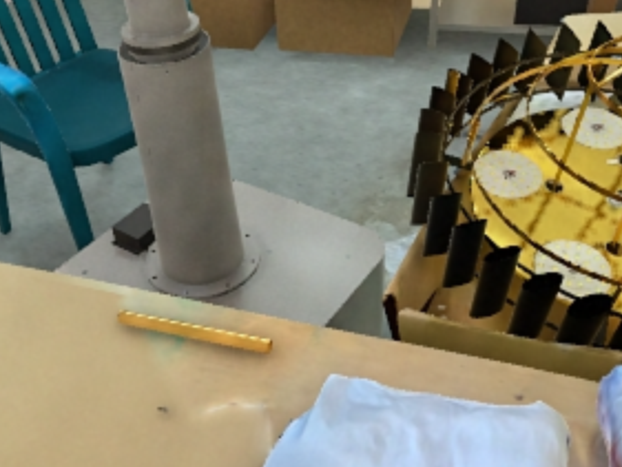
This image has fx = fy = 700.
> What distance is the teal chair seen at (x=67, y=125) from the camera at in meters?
1.73 m.
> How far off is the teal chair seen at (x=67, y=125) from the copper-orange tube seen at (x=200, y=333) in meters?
About 1.26 m, straight-line.
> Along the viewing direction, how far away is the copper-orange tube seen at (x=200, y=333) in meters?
0.63 m or so.
